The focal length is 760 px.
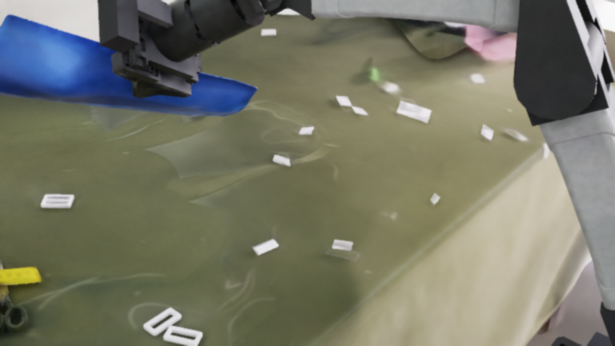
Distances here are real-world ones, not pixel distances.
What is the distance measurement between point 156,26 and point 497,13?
334mm

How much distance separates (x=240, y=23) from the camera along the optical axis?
27.97 inches

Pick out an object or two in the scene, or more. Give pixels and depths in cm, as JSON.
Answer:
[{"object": "yellow strip", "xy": [14, 275], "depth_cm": 78.4}, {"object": "offcut", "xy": [407, 110], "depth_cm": 116.2}, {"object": "white scrap", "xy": [267, 246], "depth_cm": 86.1}]

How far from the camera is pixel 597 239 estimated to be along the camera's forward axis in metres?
0.67

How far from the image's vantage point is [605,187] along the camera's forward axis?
2.104 feet

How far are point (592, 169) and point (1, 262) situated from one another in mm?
604

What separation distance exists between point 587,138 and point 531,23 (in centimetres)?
11.2

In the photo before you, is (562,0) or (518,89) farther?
(518,89)

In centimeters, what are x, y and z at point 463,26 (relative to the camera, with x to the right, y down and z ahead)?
(28.8, -27.1, 140.1)

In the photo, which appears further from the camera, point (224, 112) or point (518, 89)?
point (224, 112)

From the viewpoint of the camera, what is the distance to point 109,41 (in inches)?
26.62

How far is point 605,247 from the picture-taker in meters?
0.67

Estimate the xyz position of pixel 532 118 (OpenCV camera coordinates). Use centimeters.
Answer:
(18.6, -4.6, 62.8)

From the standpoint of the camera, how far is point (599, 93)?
1.955 ft

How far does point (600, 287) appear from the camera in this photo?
68.6 cm

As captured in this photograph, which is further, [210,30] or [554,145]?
[210,30]

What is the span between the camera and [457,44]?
1.37 meters

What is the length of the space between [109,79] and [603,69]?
0.50m
